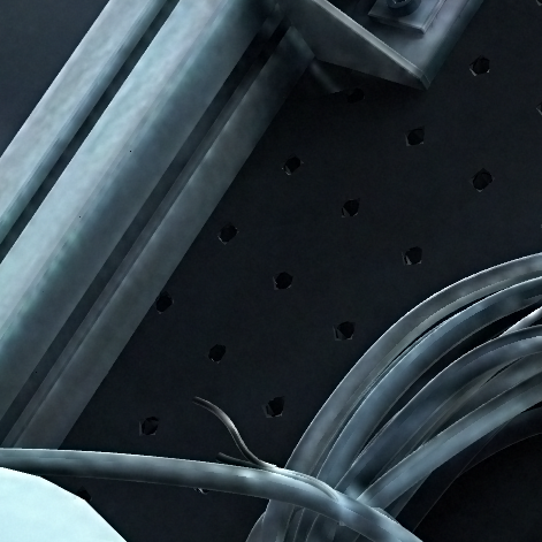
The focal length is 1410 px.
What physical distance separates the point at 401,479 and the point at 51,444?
11.3 cm

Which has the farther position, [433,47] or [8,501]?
[433,47]

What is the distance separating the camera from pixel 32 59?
0.475m

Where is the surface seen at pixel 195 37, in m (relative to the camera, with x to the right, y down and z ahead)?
(-0.019, -0.060, 0.365)

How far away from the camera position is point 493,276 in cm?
31.6

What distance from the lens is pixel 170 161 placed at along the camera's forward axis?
36.9 cm

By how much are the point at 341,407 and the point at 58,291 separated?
0.276 feet

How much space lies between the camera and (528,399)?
29.2 centimetres

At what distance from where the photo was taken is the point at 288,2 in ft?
1.227

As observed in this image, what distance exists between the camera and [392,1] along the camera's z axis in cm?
37.9

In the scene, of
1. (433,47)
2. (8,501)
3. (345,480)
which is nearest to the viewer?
(8,501)

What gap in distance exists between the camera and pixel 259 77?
0.384 metres

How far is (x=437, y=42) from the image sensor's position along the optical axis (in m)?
0.373

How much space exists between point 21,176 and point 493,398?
0.144 m

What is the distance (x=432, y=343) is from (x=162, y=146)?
9.7cm

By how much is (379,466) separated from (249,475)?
28 mm

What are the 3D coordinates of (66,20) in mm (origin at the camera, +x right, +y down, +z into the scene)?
(-68, -83, 477)

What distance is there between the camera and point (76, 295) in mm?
359

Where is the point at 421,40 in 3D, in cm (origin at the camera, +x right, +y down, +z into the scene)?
(4.0, -6.1, 37.6)

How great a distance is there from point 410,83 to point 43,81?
14.5cm

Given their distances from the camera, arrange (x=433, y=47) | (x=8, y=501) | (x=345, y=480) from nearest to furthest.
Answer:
(x=8, y=501) < (x=345, y=480) < (x=433, y=47)

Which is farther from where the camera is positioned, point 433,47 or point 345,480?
point 433,47
